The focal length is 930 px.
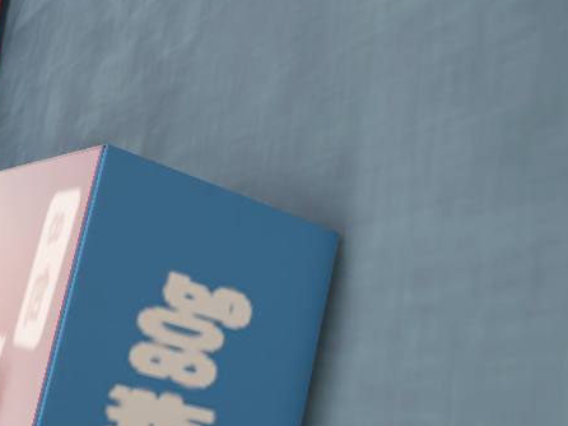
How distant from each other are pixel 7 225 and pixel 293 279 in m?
0.051

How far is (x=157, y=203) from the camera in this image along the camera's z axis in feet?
0.464

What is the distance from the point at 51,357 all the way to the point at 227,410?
0.031 m

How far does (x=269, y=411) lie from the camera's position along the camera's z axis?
152 millimetres

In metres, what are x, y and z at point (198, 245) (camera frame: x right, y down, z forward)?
(-0.013, 0.005, 0.145)

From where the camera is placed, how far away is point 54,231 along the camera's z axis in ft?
0.467

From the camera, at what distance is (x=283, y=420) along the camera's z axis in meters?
0.153

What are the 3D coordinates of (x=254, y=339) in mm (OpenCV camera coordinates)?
(-5, 21, 151)

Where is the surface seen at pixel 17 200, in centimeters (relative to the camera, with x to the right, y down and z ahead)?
(-4.6, -0.2, 16.0)

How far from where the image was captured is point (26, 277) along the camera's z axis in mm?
146

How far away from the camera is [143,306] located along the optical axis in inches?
5.47

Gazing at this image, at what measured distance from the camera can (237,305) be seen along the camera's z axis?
0.149 metres

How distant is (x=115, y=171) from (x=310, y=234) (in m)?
0.038

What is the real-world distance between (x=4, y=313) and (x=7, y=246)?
1.3cm

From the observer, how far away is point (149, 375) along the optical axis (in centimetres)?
13.9

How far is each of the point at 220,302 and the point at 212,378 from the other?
12 mm

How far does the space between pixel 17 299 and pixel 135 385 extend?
0.025 metres

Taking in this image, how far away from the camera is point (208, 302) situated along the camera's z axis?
0.146 m
